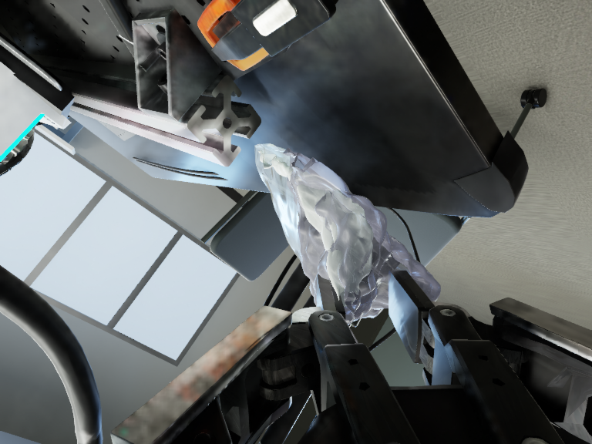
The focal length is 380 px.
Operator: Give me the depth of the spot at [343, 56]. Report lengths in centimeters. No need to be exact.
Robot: ~17 centimeters
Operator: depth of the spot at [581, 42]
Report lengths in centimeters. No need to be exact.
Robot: ~86 centimeters
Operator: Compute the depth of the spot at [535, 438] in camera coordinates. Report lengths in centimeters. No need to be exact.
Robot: ~7 centimeters
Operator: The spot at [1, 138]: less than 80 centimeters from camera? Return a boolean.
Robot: true
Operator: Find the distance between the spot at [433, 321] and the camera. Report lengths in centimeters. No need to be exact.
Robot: ~12 centimeters
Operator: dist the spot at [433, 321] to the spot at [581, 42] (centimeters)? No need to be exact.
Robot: ~105 centimeters
